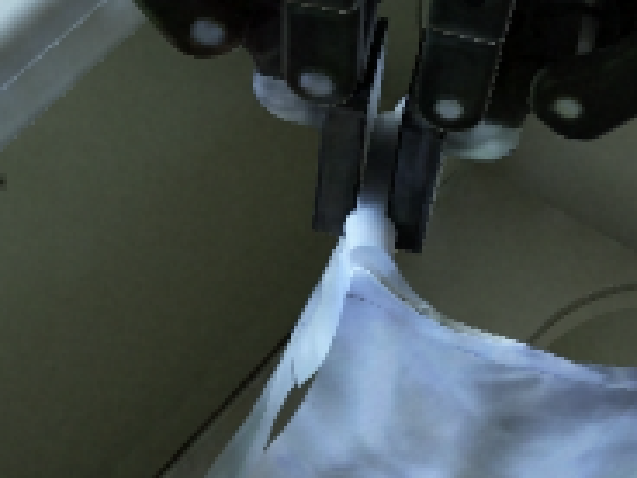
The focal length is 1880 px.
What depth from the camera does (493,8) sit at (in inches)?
10.62

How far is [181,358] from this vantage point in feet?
1.91

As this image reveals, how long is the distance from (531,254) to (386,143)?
1.161ft

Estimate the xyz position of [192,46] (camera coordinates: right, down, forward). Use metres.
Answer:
(-0.020, -0.030, 0.298)

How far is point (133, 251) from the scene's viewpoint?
1.719ft

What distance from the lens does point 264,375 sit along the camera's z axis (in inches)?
24.95

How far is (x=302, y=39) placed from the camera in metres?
0.29

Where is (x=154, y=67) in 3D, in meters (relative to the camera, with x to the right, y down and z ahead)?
(-0.042, -0.044, 0.488)

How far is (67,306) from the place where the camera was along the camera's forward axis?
1.669 ft

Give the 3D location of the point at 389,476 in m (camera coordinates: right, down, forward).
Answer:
(0.014, 0.047, 0.373)

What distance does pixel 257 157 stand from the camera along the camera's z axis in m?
0.56

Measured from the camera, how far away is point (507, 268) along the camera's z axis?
67.3 cm

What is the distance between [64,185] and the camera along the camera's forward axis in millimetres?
479

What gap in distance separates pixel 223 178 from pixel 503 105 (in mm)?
254
